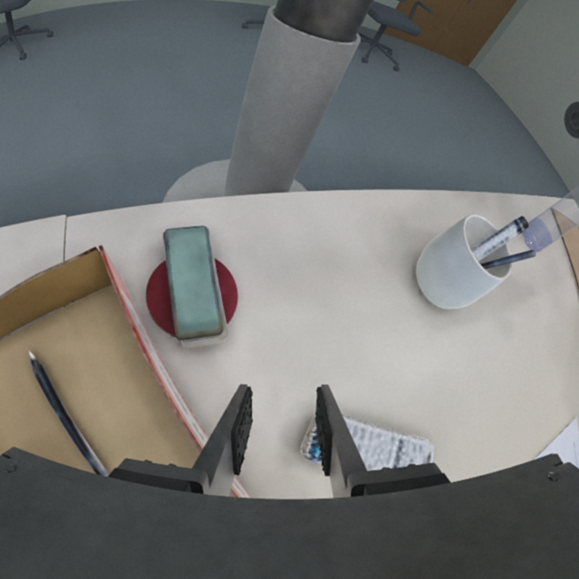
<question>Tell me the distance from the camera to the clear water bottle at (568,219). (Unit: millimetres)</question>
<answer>~428 millimetres.</answer>
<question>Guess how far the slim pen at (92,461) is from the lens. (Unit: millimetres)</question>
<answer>~209 millimetres.</answer>
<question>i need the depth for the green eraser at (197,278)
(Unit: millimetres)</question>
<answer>~277 millimetres.</answer>
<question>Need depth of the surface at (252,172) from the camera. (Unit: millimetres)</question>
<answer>~641 millimetres.</answer>
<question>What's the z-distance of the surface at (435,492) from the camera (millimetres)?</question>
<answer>~63 millimetres.</answer>
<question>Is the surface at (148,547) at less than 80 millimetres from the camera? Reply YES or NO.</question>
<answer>YES.</answer>
